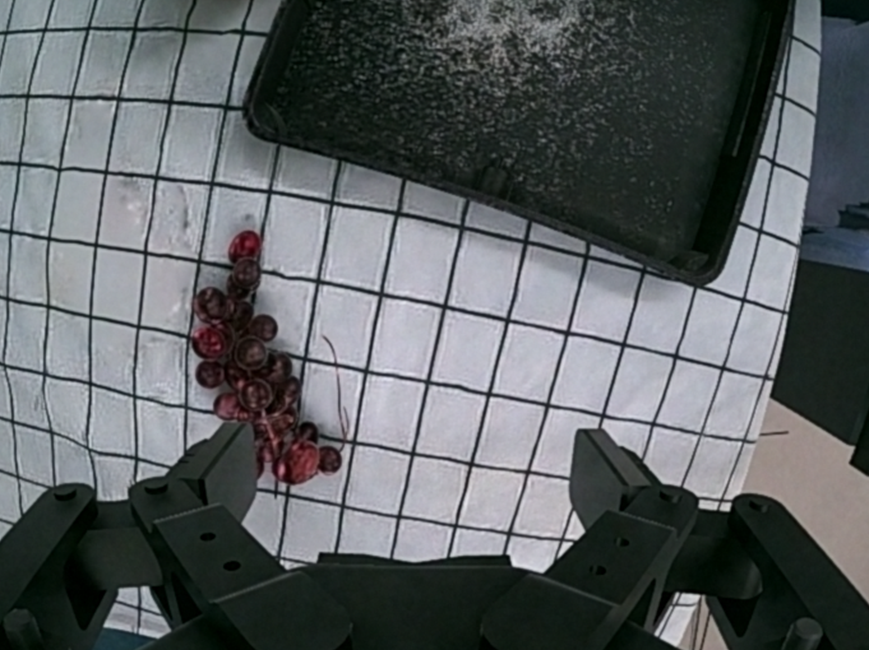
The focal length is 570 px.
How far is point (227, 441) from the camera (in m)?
0.127
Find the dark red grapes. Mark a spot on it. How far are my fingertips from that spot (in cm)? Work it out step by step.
Where the fingertips would meet: at (413, 451), depth: about 15.4 cm
Dark red grapes: at (259, 412), depth: about 31.3 cm
Forward = object depth - fingertip depth = 31.3 - 15.4 = 15.9 cm
Right of the fingertips: about -9.4 cm
Down from the fingertips: about 0.2 cm
Total distance = sqrt(forward^2 + right^2 + down^2) = sqrt(15.9^2 + (-9.4)^2 + 0.2^2) = 18.5 cm
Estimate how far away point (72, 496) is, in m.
0.092
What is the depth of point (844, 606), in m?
0.066
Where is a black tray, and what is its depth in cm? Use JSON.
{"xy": [397, 56], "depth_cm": 29.0}
